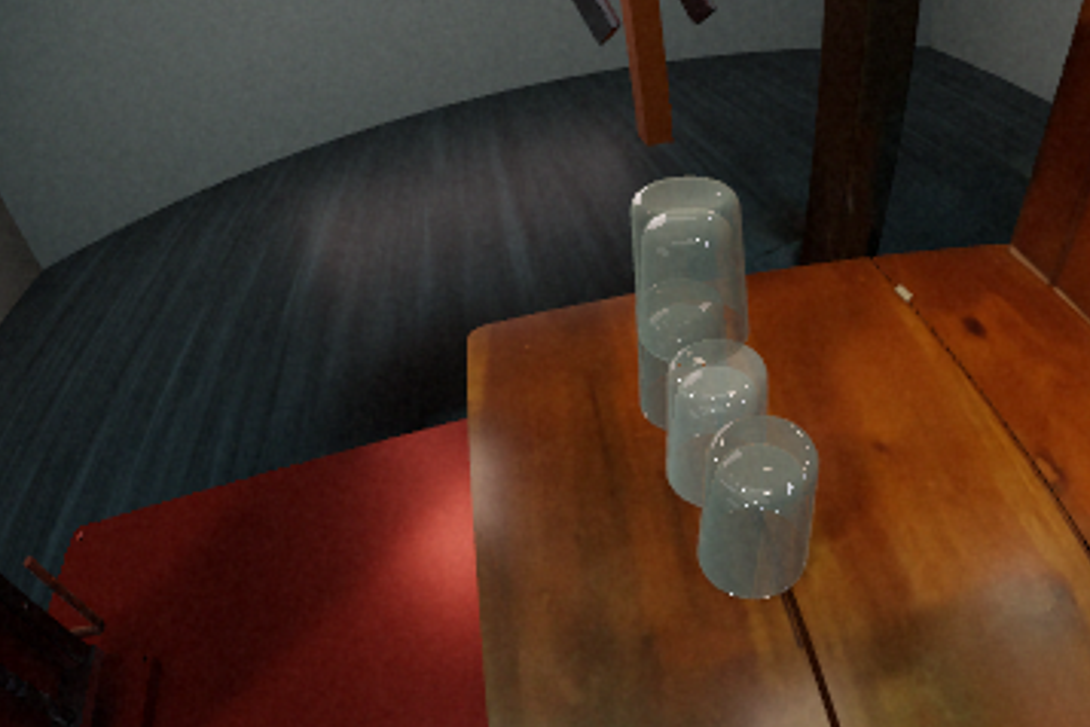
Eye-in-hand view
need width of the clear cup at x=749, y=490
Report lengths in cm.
4.3 cm

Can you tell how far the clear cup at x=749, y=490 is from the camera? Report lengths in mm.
213 mm

